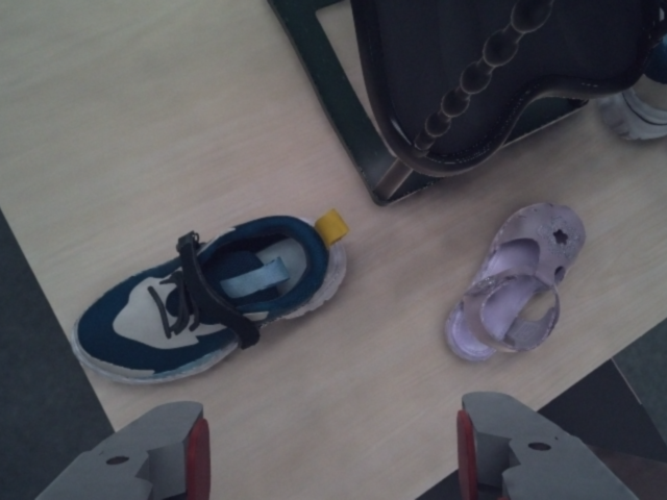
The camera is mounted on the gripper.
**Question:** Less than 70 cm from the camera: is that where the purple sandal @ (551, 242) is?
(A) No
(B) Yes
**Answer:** B

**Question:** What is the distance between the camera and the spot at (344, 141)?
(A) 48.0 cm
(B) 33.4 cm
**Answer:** A

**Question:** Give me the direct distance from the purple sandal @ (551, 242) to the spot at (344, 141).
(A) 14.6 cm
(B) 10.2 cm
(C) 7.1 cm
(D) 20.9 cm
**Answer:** D

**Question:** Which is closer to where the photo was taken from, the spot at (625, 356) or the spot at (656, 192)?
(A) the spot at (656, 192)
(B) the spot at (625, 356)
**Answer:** A

